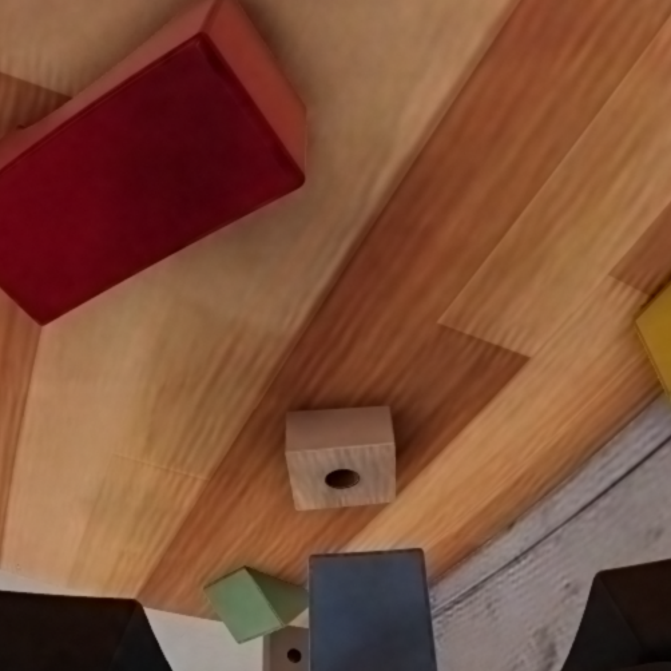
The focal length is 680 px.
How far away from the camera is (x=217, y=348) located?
0.167 metres

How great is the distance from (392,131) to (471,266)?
0.129ft

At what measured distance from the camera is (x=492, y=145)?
0.427 ft

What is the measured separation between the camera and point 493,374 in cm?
17.7

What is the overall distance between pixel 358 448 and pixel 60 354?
0.082m

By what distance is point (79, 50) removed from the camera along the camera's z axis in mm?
113

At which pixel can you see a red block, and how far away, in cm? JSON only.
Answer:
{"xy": [146, 127], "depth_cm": 9.4}

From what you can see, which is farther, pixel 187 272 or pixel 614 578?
pixel 187 272

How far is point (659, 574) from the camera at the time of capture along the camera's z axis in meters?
0.045

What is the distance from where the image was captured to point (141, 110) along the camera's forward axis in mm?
92

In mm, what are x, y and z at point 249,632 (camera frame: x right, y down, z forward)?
(-35, 119, 251)

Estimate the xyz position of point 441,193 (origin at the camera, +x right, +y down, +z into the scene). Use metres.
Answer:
(0.022, -0.030, 0.138)

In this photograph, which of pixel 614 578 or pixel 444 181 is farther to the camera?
pixel 444 181

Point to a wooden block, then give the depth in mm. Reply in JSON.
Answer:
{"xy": [345, 455], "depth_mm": 176}

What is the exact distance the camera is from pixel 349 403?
18.3 cm

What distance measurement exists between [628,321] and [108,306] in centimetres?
13.1

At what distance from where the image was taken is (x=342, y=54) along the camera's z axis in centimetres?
11.6

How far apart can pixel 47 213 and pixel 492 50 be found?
0.084 metres

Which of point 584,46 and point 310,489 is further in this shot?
point 310,489

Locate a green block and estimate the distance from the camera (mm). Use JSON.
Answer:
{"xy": [267, 596], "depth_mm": 245}
